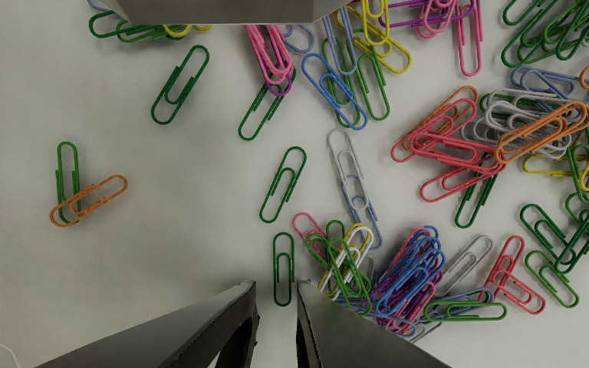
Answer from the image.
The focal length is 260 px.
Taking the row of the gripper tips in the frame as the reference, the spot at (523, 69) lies above it.
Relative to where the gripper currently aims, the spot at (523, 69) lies 3.4 inches to the right and 3.3 inches up.
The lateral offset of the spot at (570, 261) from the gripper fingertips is 4.5 inches to the right.
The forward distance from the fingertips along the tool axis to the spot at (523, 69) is 0.2 inches.
